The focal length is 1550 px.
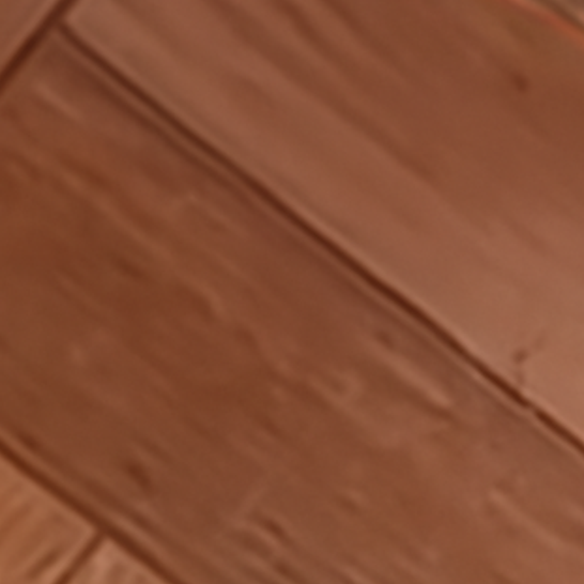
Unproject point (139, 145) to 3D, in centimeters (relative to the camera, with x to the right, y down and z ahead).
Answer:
(-2.1, -2.0, 21.3)

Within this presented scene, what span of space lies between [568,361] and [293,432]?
0.040 metres

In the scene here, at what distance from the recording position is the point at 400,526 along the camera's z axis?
0.220m

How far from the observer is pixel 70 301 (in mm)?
213

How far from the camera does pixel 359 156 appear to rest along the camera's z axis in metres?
0.217

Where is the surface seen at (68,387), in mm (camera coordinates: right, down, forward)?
(-31, 13, 214)

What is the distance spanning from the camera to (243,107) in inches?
8.47

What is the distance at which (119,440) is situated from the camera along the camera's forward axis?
0.705 ft

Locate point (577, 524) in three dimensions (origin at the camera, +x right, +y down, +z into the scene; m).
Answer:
(0.040, 0.033, 0.224)

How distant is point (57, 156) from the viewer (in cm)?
21.2

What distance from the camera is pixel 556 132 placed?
0.724ft

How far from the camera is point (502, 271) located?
22.1cm

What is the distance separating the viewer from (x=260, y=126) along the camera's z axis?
0.215m
